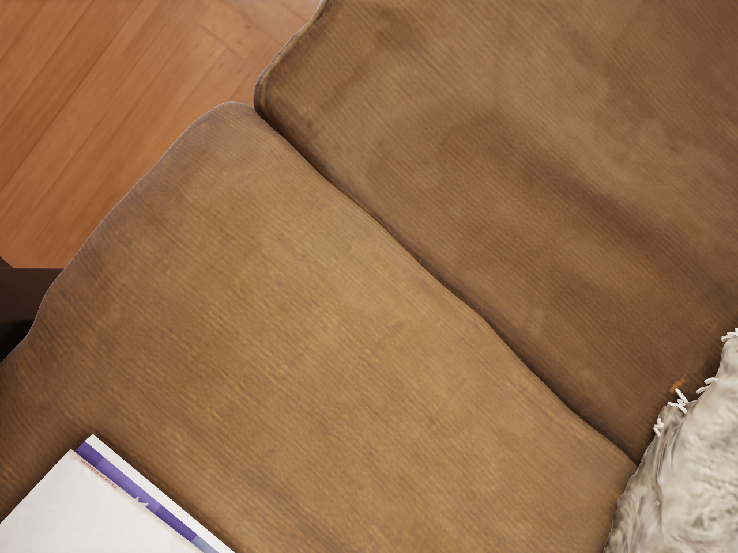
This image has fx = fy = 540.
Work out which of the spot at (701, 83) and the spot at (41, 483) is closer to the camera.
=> spot at (41, 483)
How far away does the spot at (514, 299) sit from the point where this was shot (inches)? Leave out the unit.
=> 14.4
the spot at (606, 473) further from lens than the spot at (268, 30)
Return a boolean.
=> false
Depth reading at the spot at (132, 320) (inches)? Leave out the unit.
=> 13.1
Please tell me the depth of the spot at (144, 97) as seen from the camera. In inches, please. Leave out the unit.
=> 31.8
